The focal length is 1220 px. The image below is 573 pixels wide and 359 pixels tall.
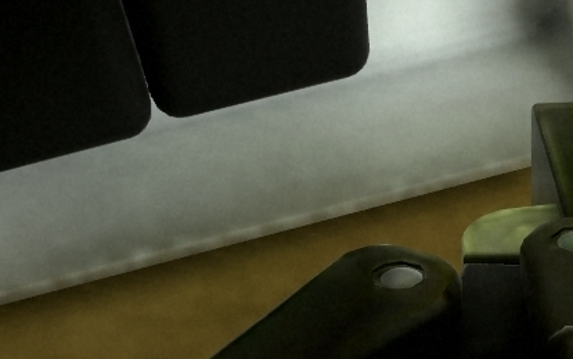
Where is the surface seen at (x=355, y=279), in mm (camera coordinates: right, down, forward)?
(7, 10, 119)

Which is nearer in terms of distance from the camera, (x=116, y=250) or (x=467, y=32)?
(x=116, y=250)

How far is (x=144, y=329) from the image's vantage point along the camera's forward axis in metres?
0.299

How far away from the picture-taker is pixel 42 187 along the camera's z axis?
1.020ft

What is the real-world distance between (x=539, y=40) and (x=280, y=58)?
0.080 meters

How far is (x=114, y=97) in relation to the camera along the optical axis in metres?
0.278

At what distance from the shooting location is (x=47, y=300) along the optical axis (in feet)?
1.010

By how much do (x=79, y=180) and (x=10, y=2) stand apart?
70 mm

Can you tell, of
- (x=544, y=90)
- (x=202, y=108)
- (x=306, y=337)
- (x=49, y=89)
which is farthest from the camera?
(x=544, y=90)

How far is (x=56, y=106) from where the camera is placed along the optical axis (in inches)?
10.86

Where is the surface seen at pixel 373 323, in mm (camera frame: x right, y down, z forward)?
(8, 13, 111)

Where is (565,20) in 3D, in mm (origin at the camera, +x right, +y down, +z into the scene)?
(74, -42, 321)

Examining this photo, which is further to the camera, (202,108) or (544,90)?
(544,90)

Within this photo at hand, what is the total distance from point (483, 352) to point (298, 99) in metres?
0.206

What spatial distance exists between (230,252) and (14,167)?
58mm

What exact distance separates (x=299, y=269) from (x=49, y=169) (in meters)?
0.068

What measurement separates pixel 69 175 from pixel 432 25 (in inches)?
3.96

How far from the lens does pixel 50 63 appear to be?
26.6 centimetres

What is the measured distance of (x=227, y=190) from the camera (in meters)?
0.307

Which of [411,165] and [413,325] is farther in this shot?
[411,165]

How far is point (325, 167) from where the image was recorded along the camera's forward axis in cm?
30.9

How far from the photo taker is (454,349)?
0.118 m

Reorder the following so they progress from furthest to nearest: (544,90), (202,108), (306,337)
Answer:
(544,90), (202,108), (306,337)
